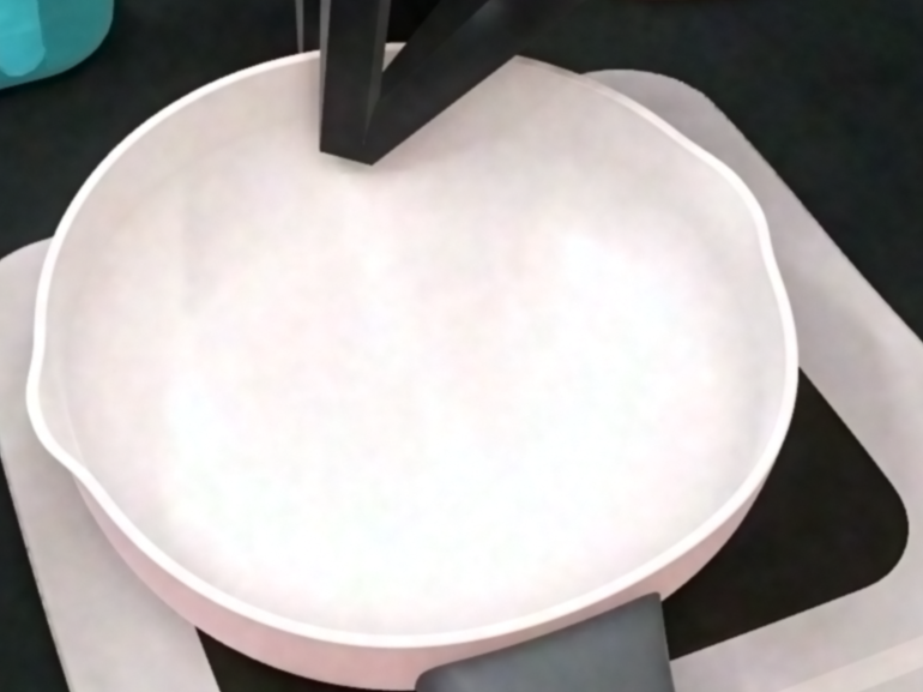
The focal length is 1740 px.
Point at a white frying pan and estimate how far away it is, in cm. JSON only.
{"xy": [462, 408], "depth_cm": 28.7}
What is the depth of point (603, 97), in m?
0.292
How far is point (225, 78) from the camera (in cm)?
30.0
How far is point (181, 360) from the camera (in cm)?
29.7
